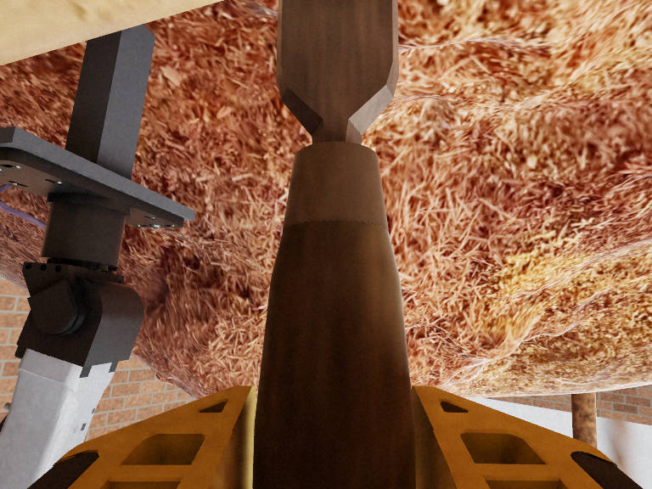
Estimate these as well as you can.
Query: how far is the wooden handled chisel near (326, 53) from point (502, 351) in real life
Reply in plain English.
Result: distance from point (502, 351) to the wooden handled chisel near (326, 53) is roughly 28.7 in
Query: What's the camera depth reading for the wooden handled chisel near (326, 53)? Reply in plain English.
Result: Seen from the camera, the wooden handled chisel near (326, 53) lies at a depth of 3.6 in.
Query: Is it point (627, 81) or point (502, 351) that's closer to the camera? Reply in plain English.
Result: In this photo, of point (627, 81) and point (502, 351), the one closer to the camera is point (627, 81).
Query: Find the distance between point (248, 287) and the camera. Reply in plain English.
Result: In camera coordinates, point (248, 287) has a depth of 27.0 in.
